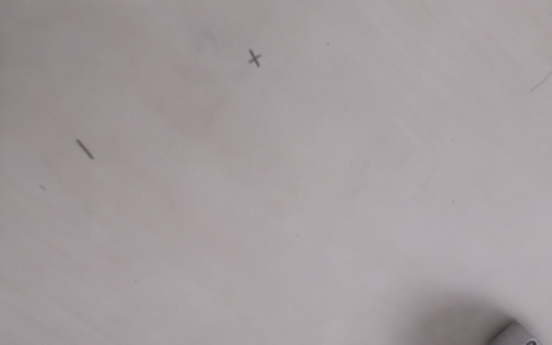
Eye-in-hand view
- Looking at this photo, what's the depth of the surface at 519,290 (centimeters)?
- 40.7 centimeters.
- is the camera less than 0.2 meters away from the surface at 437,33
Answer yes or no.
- No.
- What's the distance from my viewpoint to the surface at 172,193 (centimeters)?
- 34.2 centimeters.
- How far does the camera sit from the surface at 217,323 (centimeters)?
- 37.2 centimeters.
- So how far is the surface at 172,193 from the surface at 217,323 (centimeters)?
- 9.2 centimeters.
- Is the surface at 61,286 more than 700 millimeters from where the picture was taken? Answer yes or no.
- No.
